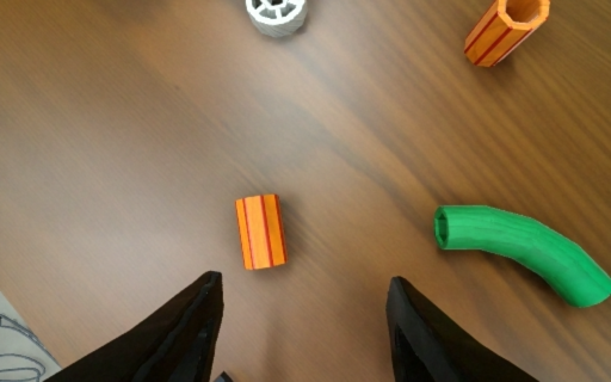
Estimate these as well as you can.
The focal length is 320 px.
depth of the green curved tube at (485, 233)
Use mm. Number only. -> 144
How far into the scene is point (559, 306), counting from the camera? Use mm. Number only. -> 159
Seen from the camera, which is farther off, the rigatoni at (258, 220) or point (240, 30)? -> point (240, 30)
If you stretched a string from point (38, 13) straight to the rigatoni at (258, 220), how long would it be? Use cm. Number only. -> 18.8
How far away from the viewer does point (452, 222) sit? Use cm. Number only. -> 14.5
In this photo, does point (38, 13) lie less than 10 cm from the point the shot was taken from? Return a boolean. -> false
